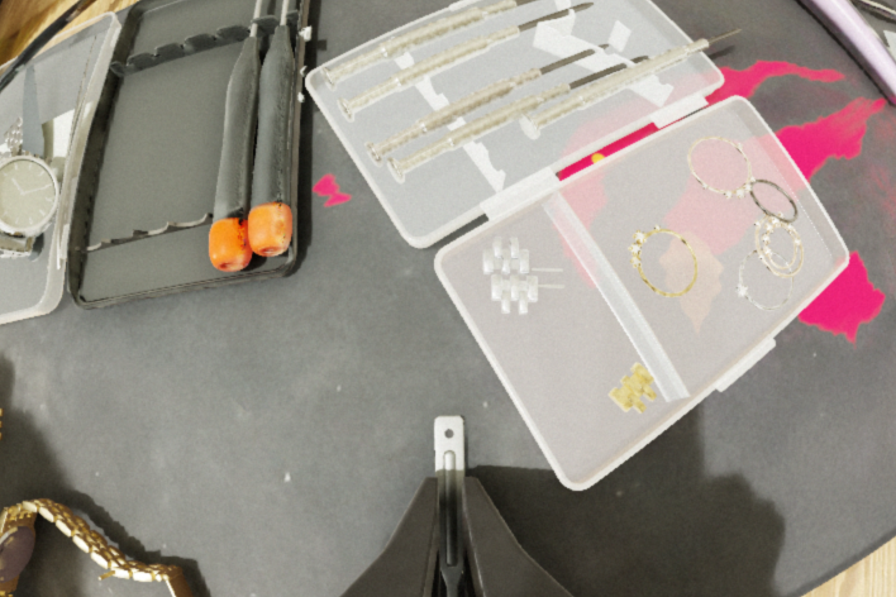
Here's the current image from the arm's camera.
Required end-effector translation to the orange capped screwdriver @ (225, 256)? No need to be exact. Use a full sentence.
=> The arm brings its fingertips to the orange capped screwdriver @ (225, 256) by translating the gripper 5 centimeters to the left, 5 centimeters up and 3 centimeters forward.
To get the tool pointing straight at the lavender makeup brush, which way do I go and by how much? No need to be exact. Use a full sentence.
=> The planar move that aligns the end effector with the lavender makeup brush is 16 centimeters to the right and 15 centimeters up.
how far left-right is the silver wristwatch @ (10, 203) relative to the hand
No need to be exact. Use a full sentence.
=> The left/right gap between the gripper fingers and the silver wristwatch @ (10, 203) measures 13 centimeters to the left.
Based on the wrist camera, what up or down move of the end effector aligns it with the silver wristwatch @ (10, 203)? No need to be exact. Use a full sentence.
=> The up/down offset of the silver wristwatch @ (10, 203) from the tool axis, in the gripper's frame, is 7 centimeters up.
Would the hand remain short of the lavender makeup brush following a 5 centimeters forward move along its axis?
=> yes
